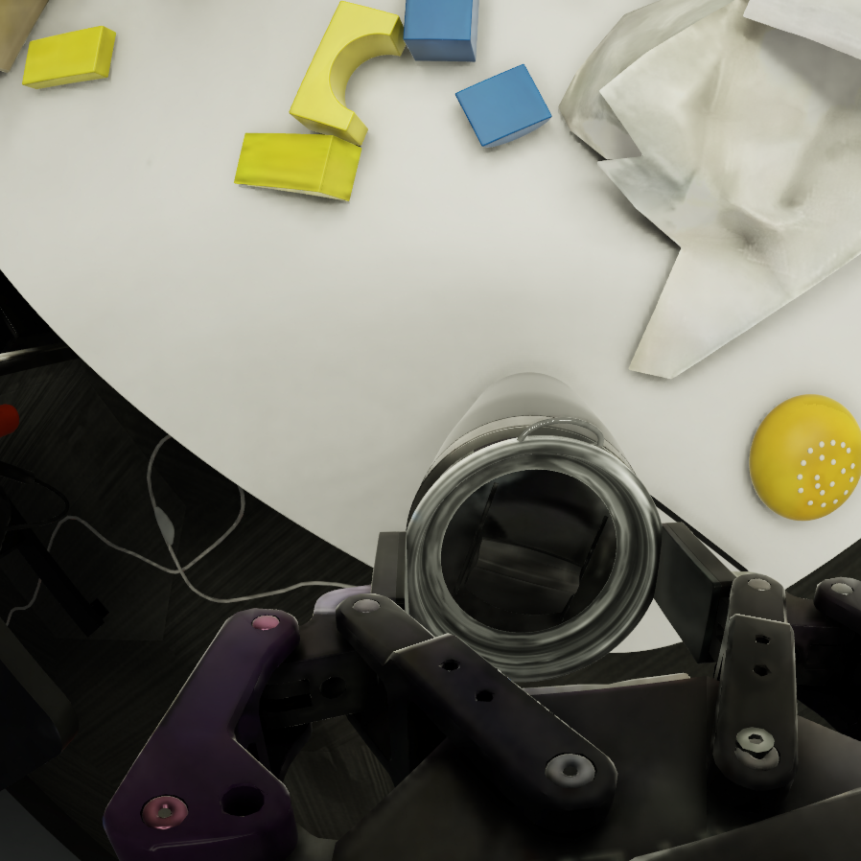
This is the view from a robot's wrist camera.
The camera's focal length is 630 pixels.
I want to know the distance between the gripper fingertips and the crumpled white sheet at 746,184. The separation between the fingertips and the crumpled white sheet at 746,184 measures 18.2 centimeters.
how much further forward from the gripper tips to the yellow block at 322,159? The approach-axis offset between the TCP and the yellow block at 322,159 is 13.2 centimeters.
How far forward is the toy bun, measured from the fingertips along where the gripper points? Measured along the approach axis, the fingertips are short of the toy bun by 9.8 centimeters.
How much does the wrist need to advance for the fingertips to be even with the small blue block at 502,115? In the pointing direction, the distance still to close between the jaws and the small blue block at 502,115 is 12.6 centimeters.
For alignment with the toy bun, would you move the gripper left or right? Relative to the gripper, the toy bun is on the right.
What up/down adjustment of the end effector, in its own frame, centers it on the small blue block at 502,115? The gripper's vertical error to the small blue block at 502,115, expressed in its own frame, is 14.8 centimeters up.
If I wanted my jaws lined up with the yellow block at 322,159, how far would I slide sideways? With respect to the gripper tips, the lateral displacement of the yellow block at 322,159 is 7.3 centimeters left.
